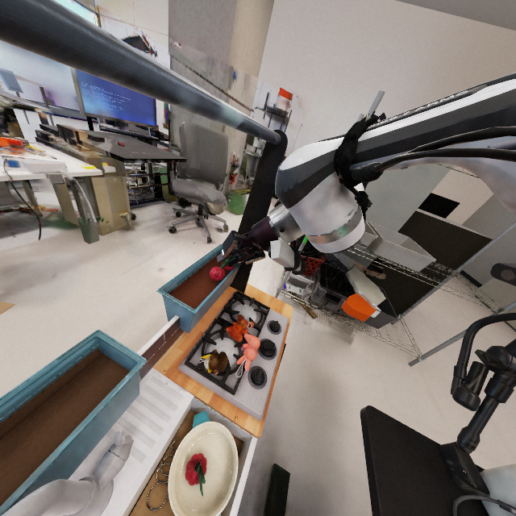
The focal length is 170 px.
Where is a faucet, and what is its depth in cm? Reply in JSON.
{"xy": [110, 461], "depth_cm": 24.3}
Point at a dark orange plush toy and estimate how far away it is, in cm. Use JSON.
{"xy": [238, 336], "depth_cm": 45.7}
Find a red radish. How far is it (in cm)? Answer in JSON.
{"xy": [198, 459], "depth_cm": 33.7}
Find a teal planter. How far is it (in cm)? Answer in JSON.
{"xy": [198, 284], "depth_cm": 45.6}
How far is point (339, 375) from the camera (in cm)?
110.7
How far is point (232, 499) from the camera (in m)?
0.299
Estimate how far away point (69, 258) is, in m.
1.213
